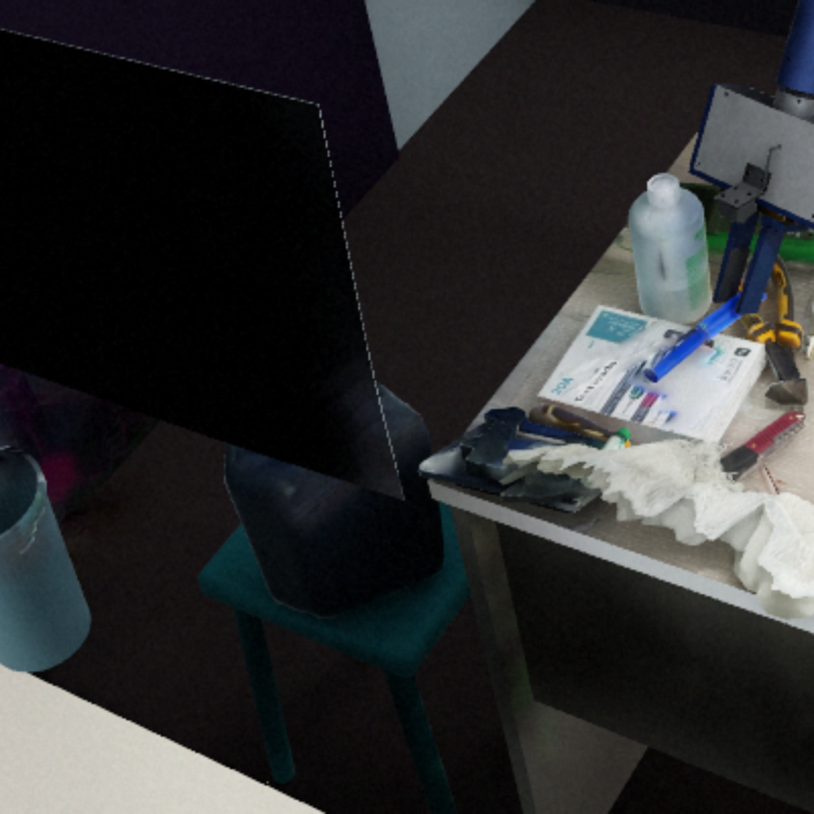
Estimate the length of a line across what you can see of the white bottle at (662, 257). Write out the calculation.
True span ≈ 6.9 cm
Edge pixels: (635, 261), (707, 253)
Span in the image = √((707 - 635)² + (261 - 253)²) = 72 px
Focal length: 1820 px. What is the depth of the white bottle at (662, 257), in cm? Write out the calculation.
Distance from the camera = focal length × true span / span in the image = 1820 × 6.9 / 72 = 174.4 cm
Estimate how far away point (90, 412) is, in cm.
276.0
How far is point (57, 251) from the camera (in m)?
1.748
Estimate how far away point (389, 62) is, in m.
3.212
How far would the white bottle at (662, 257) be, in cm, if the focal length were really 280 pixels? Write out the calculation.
Distance from the camera = focal length × true span / span in the image = 280 × 6.9 / 72 = 26.8 cm
